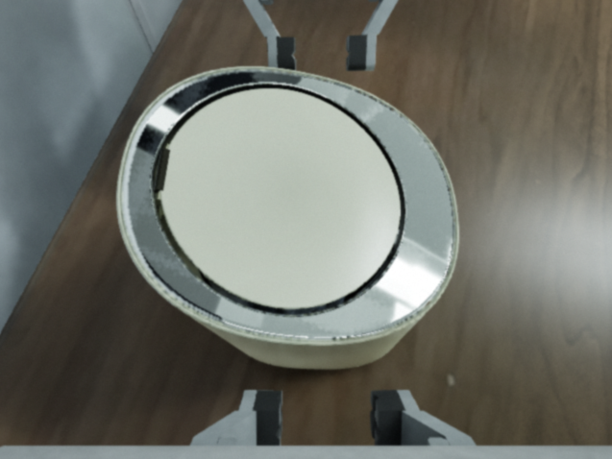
Quick one: depth of the spot at (555, 116)? I need it in cm. Answer: 35.2
Quick one: depth of the spot at (258, 284)? I need it in cm. Answer: 15.5
Quick one: depth of the cream colored bin located at (249, 147)? I need it in cm. Answer: 17.3
Quick one: depth of the spot at (100, 329)? I need it in cm. Answer: 28.7
Quick one: depth of the spot at (215, 265)? I need it in cm. Answer: 15.3
Quick one: depth of the spot at (305, 7)? I need it in cm. Answer: 39.5
